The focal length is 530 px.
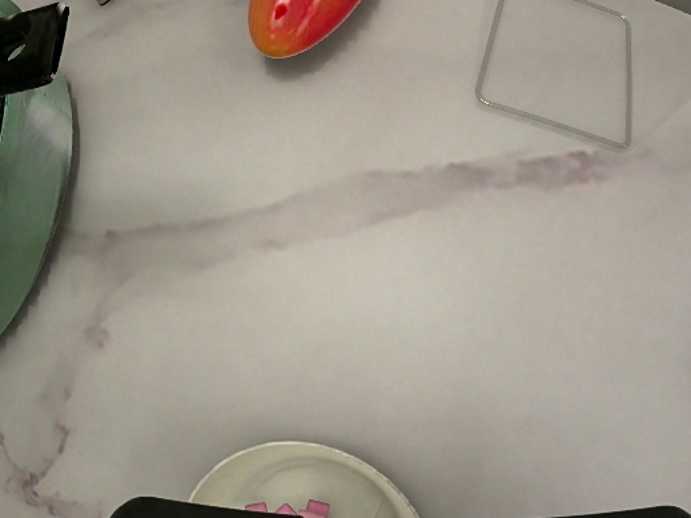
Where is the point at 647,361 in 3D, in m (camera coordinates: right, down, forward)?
(0.168, 0.058, 0.256)

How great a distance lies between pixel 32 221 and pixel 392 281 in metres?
0.21

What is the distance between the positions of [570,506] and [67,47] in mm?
456

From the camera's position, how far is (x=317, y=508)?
9.89 inches

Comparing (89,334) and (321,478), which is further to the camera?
(89,334)

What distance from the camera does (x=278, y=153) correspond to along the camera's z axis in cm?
30.3

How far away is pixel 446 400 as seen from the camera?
26.5 cm

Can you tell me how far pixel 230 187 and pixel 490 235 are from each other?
0.15 metres

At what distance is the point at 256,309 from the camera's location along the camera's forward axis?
285mm

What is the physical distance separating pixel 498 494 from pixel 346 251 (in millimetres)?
156

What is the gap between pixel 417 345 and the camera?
27.2 centimetres

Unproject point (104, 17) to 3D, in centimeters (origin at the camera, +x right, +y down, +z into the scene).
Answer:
(-18.6, -18.2, 34.4)

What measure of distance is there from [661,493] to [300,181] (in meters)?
0.28

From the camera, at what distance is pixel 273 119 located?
308mm

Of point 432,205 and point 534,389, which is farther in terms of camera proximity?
point 432,205

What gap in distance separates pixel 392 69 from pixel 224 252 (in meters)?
0.15

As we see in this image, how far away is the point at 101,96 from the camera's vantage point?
1.073ft

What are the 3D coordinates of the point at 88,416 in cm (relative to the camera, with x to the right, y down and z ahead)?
(-15.6, 9.3, 28.2)

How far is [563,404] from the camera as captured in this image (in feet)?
0.84

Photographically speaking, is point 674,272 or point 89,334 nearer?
point 674,272

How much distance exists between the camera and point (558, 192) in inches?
11.09
